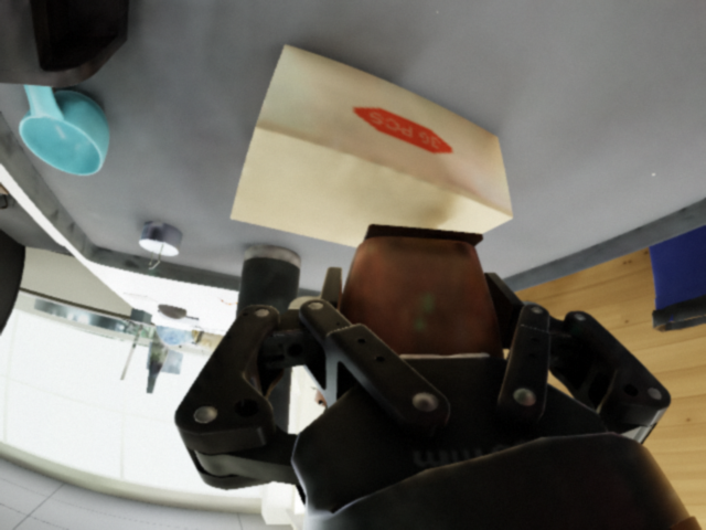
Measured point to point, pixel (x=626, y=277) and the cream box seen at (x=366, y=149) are 190.5 cm apart.
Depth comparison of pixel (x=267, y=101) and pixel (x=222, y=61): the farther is pixel (x=222, y=61).
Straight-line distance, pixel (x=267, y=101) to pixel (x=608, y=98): 18.0 cm.
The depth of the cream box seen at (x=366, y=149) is 13.1 cm.
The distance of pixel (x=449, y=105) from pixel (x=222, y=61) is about 12.4 cm.
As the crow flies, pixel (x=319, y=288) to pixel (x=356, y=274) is 41.3 cm.
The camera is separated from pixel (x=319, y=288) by 54.8 cm.
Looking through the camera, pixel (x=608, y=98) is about 13.1 cm away.
